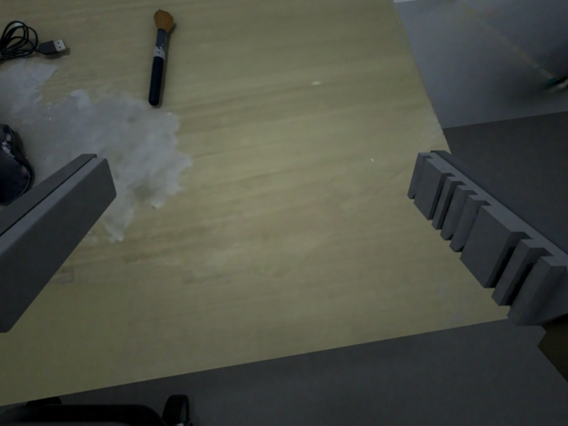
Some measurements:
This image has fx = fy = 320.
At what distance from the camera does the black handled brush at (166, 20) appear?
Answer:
42 centimetres.
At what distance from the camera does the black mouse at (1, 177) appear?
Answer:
34 centimetres.
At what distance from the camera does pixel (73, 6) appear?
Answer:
44 centimetres.
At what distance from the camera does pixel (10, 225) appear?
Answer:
5 centimetres.
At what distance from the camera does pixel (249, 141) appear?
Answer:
40 centimetres.
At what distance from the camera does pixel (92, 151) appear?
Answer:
38 centimetres.
